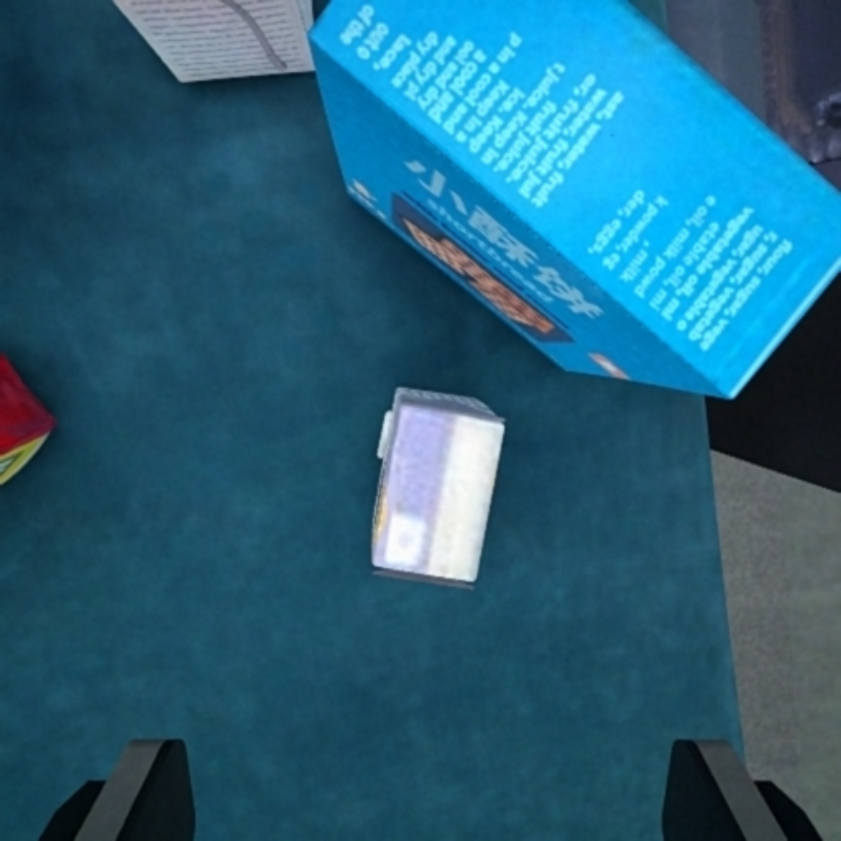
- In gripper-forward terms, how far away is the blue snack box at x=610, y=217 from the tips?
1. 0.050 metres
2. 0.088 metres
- 2.
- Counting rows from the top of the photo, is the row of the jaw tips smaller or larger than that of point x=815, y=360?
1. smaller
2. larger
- 2.
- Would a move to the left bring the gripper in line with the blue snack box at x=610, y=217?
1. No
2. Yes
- 1.
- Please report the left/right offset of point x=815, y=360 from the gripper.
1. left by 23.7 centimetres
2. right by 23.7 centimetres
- 2.
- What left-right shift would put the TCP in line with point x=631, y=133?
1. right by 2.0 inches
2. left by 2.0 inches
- 1.
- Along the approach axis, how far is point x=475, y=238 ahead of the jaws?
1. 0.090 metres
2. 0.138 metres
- 2.
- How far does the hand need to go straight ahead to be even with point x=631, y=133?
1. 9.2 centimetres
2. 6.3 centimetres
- 1.
